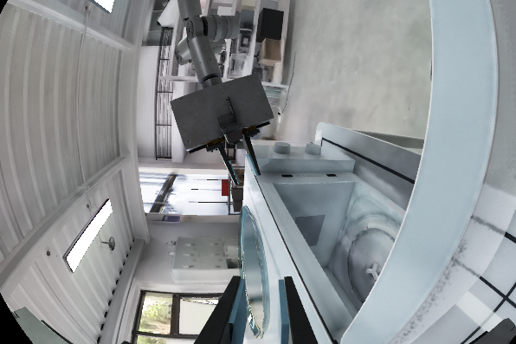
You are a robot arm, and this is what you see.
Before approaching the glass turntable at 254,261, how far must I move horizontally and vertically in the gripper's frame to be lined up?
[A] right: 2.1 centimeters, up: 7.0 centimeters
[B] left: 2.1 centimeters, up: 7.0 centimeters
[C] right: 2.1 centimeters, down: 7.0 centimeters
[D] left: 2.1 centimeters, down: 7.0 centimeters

[D] left: 2.1 centimeters, down: 7.0 centimeters

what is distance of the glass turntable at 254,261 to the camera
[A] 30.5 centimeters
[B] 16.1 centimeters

[A] 30.5 centimeters

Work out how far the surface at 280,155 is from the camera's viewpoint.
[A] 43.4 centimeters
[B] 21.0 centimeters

[A] 43.4 centimeters

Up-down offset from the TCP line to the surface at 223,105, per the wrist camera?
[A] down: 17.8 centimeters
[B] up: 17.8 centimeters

[B] up: 17.8 centimeters

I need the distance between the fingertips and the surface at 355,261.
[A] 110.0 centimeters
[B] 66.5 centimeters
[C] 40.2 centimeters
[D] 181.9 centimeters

[C] 40.2 centimeters

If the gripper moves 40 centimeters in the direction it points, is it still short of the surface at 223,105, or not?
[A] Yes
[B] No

[B] No

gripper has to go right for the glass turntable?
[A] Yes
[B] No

[B] No

